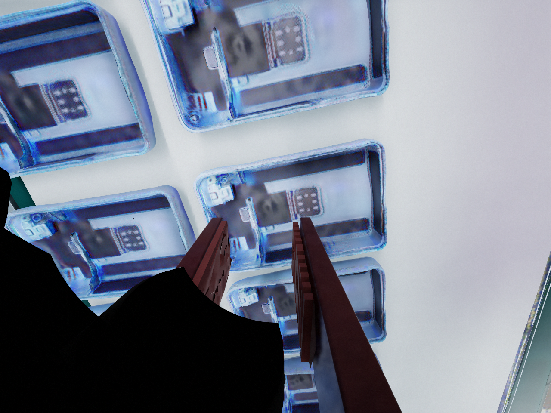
- The spot at x=298, y=355 — how much sideways and how much up or down to line up?
- Right 2.4 cm, down 13.3 cm.
- How far is the spot at x=175, y=235 from the end of the gripper fingers?
- 8.4 cm.
- Does reaching the spot at x=380, y=253 mean moving the hand left or right?
- Right.
